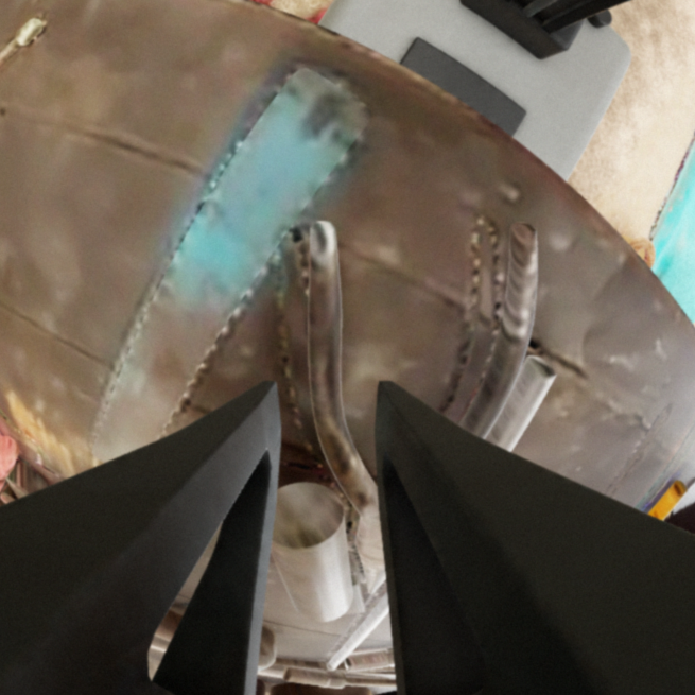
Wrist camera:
From the viewpoint of this photo, the hollow grey metal cylinder at (x=309, y=542) is 9.2 centimeters away.
From the viewpoint of this photo, the small screw at (x=24, y=42) is 4.6 centimeters away.
From the viewpoint of this photo, the flat rectangular strip at (x=241, y=227) is 7.5 centimeters away.
From the viewpoint of this photo, the surface at (x=218, y=332) is 8.6 centimeters away.
